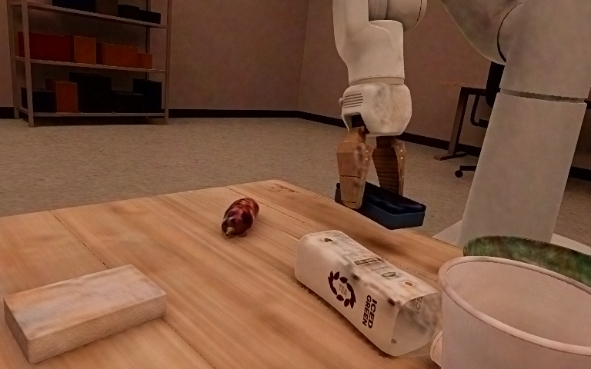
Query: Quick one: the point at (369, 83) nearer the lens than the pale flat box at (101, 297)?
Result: No
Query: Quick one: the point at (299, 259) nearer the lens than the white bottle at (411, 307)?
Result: No
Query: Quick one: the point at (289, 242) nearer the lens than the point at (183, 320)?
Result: No
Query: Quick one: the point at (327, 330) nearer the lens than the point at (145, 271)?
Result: Yes
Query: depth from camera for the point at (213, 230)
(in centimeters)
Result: 61.1 centimetres
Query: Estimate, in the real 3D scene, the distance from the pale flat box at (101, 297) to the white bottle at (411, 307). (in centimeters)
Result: 27.2 centimetres
